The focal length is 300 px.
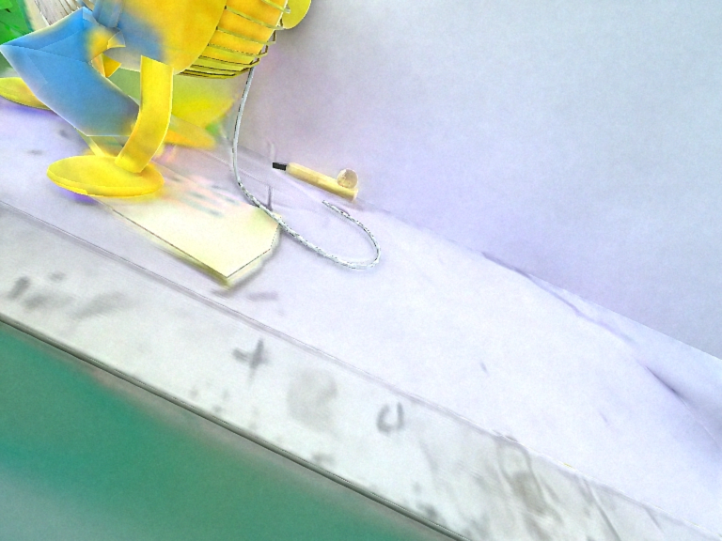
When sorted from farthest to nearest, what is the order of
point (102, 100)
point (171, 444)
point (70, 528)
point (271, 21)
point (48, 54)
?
point (271, 21) > point (102, 100) > point (48, 54) > point (171, 444) > point (70, 528)

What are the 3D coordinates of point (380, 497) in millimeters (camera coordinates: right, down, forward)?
(7, 86, 113)

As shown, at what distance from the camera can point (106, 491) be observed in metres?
0.091

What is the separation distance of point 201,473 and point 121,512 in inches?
0.85

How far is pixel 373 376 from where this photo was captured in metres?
0.157

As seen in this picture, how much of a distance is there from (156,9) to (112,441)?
206 mm

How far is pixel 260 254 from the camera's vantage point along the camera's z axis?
206 mm

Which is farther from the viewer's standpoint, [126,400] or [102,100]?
[102,100]

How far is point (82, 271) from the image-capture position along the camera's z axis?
0.147 metres

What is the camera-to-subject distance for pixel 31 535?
0.080 m

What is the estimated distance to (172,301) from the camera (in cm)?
15.1

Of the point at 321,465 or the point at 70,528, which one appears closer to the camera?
the point at 70,528

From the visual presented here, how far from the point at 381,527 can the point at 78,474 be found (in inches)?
3.94

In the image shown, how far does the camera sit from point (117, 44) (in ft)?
0.544

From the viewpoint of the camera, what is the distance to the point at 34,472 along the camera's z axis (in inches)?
3.51

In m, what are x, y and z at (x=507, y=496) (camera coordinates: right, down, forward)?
(0.063, 0.097, 0.129)

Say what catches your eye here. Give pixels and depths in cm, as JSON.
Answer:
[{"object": "white cable", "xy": [337, 259], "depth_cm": 23.0}]

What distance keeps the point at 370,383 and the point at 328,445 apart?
0.126ft
